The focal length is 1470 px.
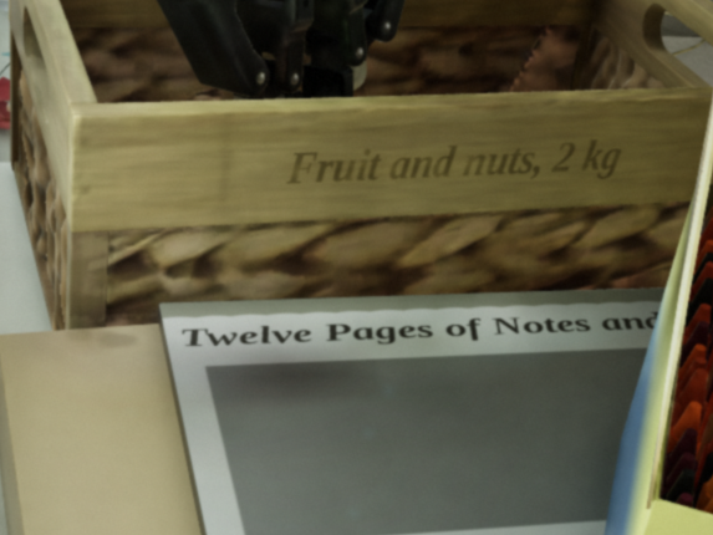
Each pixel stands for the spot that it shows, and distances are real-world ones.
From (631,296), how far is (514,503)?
0.132 meters

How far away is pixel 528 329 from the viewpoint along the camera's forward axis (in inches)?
20.92

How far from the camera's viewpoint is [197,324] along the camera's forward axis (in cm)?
50.8

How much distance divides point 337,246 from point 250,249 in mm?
33

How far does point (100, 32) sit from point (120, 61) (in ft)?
0.054

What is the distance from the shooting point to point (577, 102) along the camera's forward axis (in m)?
0.541

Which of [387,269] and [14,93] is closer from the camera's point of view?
[387,269]

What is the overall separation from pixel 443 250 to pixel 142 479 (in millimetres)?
162

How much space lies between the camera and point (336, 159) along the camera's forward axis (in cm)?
52.3

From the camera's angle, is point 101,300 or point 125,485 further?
point 101,300

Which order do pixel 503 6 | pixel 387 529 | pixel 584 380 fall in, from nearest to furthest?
pixel 387 529 < pixel 584 380 < pixel 503 6

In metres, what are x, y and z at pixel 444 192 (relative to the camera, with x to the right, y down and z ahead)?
(0.033, -0.028, 0.544)

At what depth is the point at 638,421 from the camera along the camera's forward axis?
42.0cm

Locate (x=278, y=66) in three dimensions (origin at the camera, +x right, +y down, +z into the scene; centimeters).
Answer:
(-3.0, -7.6, 55.5)

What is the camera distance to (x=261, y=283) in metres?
0.543

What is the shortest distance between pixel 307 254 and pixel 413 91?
21.4 centimetres

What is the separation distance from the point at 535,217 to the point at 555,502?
0.466 ft

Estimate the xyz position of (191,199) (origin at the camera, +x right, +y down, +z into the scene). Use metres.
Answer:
(-0.058, -0.024, 0.514)

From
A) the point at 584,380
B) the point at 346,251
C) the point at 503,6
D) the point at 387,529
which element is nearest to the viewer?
the point at 387,529

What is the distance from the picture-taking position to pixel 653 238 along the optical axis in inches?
23.16

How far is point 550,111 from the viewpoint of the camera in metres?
0.540

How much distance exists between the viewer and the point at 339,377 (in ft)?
1.621

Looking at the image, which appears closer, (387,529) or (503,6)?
(387,529)
